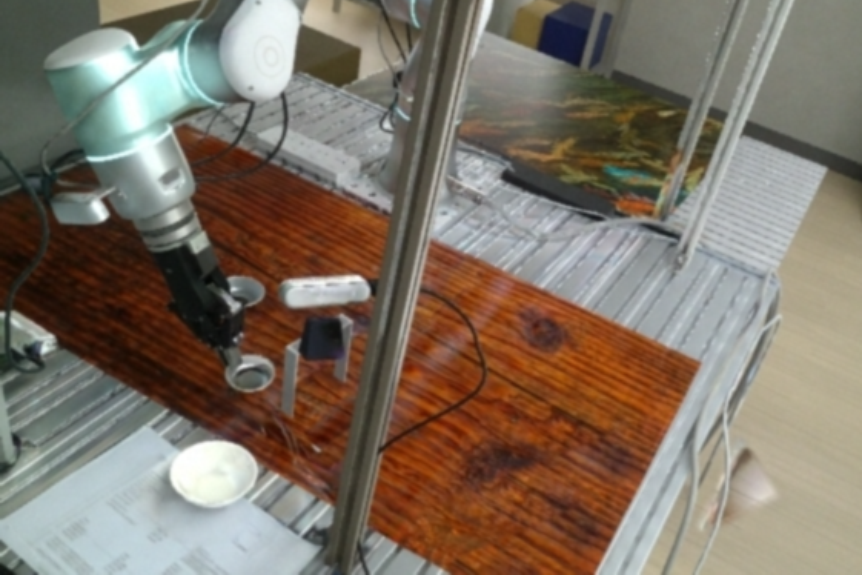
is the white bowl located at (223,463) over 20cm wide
Nope
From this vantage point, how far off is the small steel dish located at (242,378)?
116.1cm
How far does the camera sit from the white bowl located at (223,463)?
108.0cm
